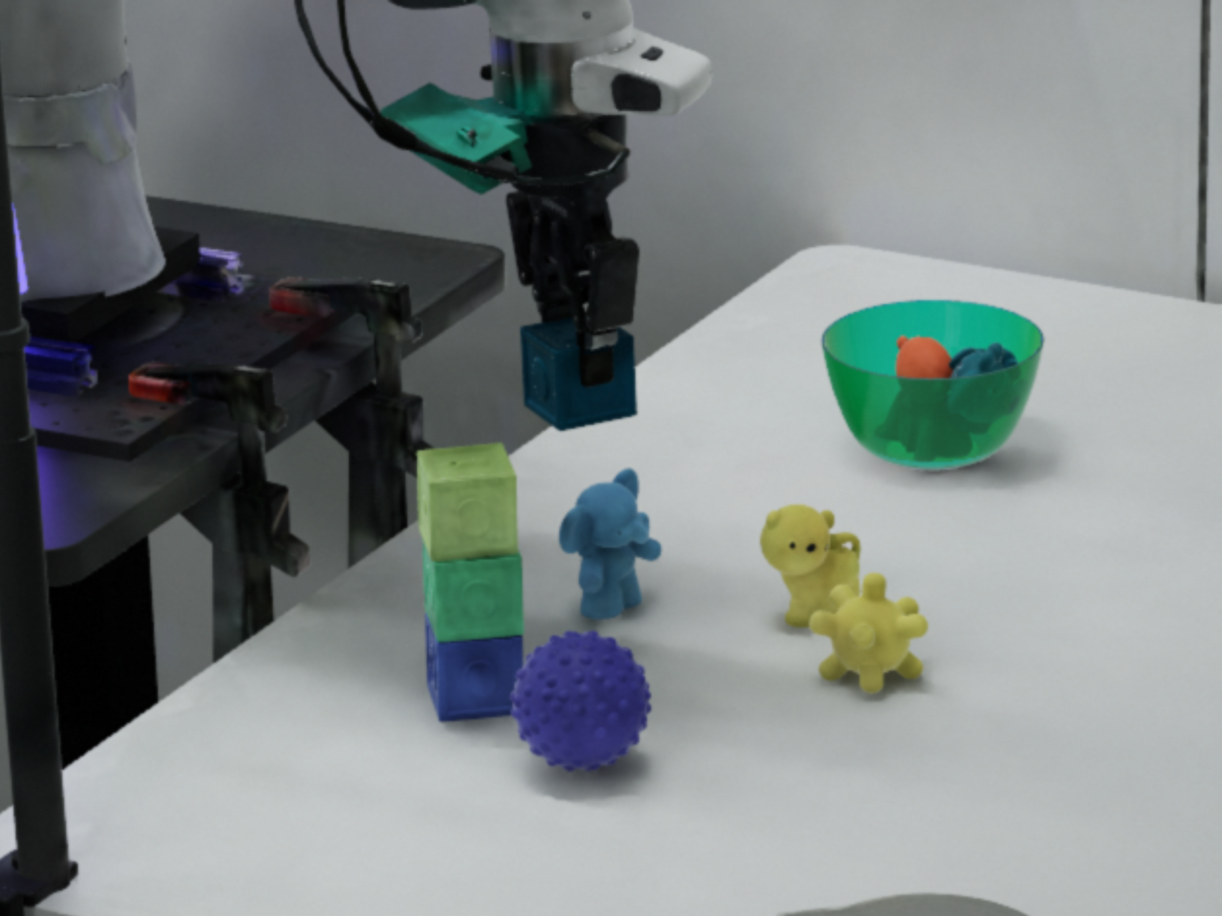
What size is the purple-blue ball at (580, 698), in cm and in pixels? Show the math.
True size ≈ 8.2 cm
Opposite edges: (580, 633), (580, 769)
Size in the image = 769 - 633 = 136 px
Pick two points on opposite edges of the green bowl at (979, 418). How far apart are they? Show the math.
True size ≈ 13.6 cm
Opposite edges: (830, 384), (1032, 384)
Size in the image = 1032 - 830 = 202 px
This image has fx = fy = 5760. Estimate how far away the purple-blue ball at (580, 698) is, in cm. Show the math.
Distance = focal length · true size / size in the image = 5760 · 8.2 / 136 = 347.3 cm
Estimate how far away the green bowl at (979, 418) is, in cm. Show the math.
Distance = focal length · true size / size in the image = 5760 · 13.6 / 202 = 387.8 cm
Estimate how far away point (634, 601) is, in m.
3.722
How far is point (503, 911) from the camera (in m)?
3.330
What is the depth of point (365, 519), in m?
3.930
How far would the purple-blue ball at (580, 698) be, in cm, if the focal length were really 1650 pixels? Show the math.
Distance = focal length · true size / size in the image = 1650 · 8.2 / 136 = 99.5 cm
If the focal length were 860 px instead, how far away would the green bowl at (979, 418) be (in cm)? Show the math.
Distance = focal length · true size / size in the image = 860 · 13.6 / 202 = 57.9 cm
